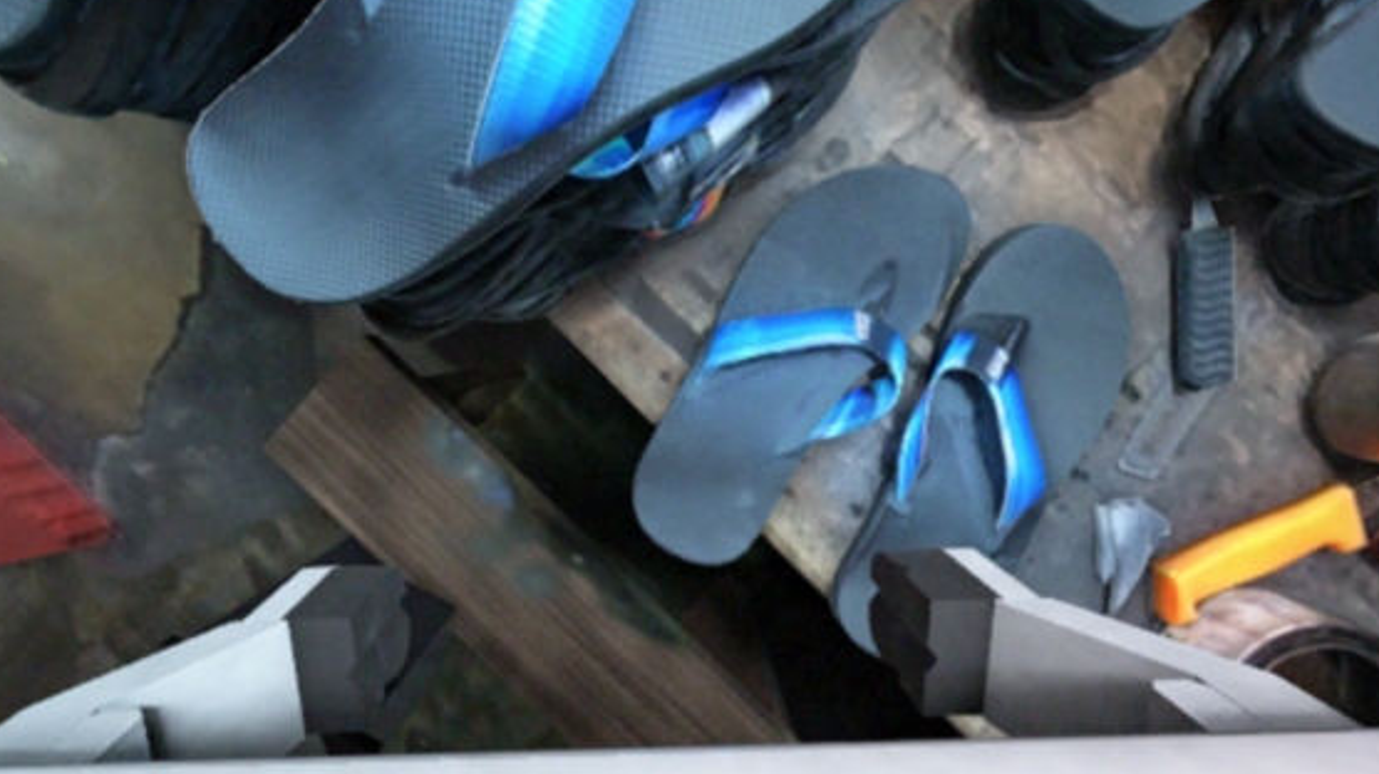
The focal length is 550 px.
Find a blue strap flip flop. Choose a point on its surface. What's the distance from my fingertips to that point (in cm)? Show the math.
Where the fingertips would meet: pixel (637, 594), depth ~ 9.3 cm
Blue strap flip flop: pixel (1047, 398), depth ~ 33.0 cm
Ahead = object depth - fingertip depth = 33.0 - 9.3 = 23.7 cm
Right of the fingertips ~ 25.4 cm
Down from the fingertips ~ -2.9 cm
Straight-line distance = sqrt(ahead**2 + right**2 + down**2) = sqrt(23.7**2 + 25.4**2 + (-2.9)**2) = 34.9 cm
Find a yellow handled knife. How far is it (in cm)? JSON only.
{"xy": [1281, 529], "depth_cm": 32.0}
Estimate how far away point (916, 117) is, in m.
0.330
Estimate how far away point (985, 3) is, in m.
0.322
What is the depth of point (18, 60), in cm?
17.3
